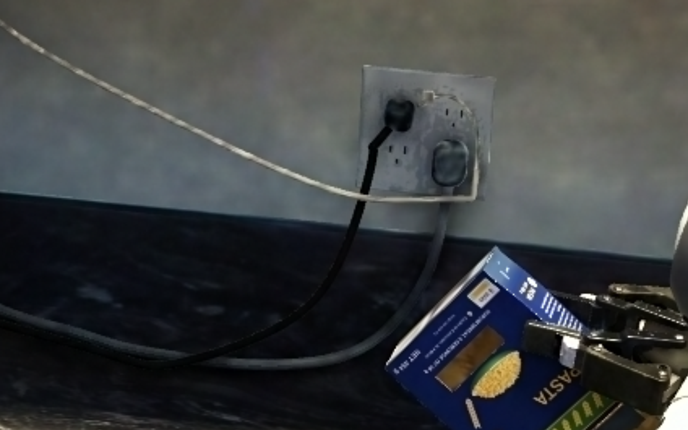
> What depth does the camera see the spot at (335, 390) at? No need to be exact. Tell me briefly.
1.8 m or so.
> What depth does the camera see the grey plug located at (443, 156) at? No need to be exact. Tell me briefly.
1.8 m or so.
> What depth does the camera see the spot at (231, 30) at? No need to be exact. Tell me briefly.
1.8 m or so.
